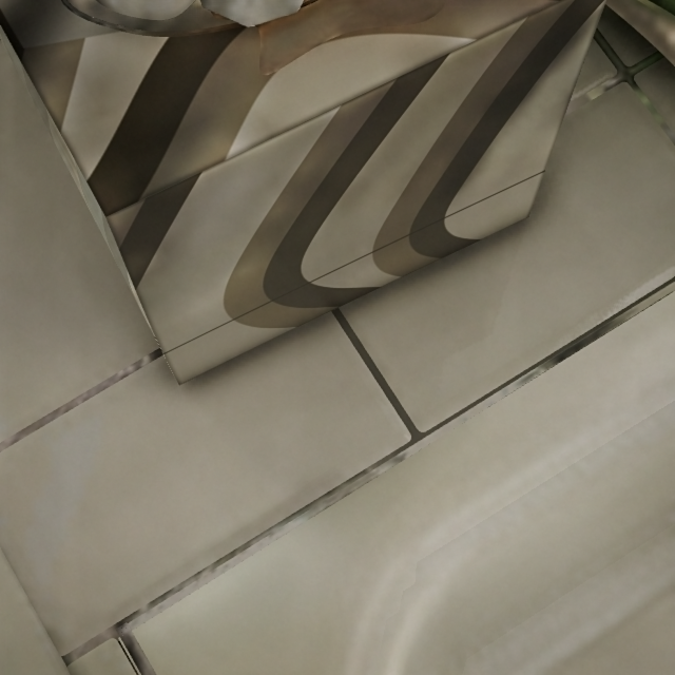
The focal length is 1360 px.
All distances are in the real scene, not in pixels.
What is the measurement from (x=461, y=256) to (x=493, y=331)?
0.078ft

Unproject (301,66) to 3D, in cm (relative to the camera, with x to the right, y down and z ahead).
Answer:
(-0.7, -5.2, 26.1)

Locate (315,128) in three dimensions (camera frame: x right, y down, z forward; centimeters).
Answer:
(-0.4, -4.0, 26.2)

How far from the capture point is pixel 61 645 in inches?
14.17

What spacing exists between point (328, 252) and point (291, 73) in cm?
8.2

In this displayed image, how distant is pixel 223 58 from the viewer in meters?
0.261

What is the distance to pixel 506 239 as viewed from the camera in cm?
39.0

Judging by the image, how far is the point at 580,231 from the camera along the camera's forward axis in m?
0.390

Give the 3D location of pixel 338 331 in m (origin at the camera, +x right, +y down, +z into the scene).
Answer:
(0.000, -0.002, 0.383)

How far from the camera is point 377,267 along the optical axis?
1.205 feet

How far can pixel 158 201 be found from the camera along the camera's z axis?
0.257m

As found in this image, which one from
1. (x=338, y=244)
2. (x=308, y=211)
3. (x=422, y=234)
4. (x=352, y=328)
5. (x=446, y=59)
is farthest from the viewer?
(x=352, y=328)

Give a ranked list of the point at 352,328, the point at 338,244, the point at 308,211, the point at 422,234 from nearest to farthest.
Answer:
1. the point at 308,211
2. the point at 338,244
3. the point at 422,234
4. the point at 352,328

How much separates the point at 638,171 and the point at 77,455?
0.589 feet

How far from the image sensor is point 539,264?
387mm

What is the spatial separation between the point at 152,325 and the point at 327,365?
0.073m

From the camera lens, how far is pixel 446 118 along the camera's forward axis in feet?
0.961

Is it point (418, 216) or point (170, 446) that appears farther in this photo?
point (170, 446)

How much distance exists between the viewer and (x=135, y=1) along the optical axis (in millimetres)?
256

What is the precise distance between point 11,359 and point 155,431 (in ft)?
0.152

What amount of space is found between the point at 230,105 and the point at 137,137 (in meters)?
0.019

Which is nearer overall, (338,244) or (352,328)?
(338,244)

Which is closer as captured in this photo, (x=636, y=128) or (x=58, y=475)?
(x=58, y=475)
